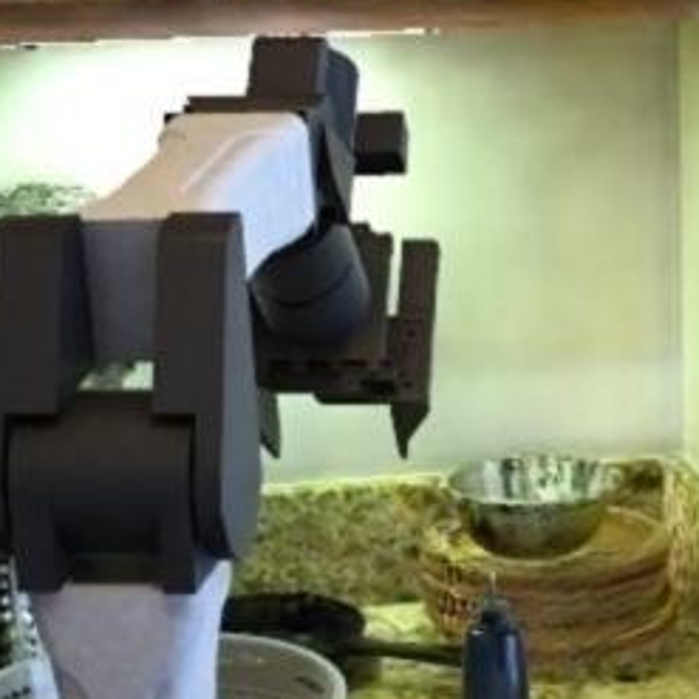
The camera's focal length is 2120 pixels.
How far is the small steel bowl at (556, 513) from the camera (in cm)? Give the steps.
Real size: about 11.2 cm
Edges: (455, 507), (607, 507)
Apparent size = 607 - 455 = 152 px
Depth = focal length * real size / apparent size = 2120 * 11.2 / 152 = 156.2 cm
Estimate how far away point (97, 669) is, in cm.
76.5
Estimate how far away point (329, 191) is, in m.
0.982
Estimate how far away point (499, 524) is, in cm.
154.3
